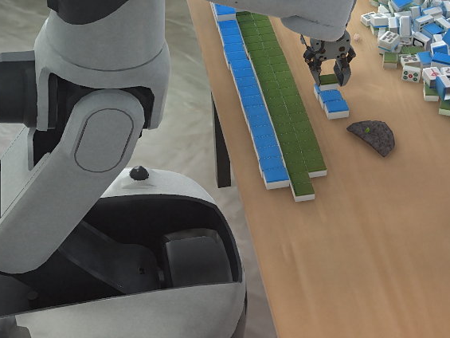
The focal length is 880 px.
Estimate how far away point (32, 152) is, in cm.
180.0
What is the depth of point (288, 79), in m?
1.83
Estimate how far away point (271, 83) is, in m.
1.82
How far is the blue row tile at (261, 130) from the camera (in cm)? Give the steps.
Real span ≈ 4.7 cm
Edge pixels: (251, 134), (273, 127)
Apparent span = √((273 - 251)² + (134 - 127)²) = 23 px
Depth = focal length × real span / apparent span = 880 × 4.7 / 23 = 179.8 cm
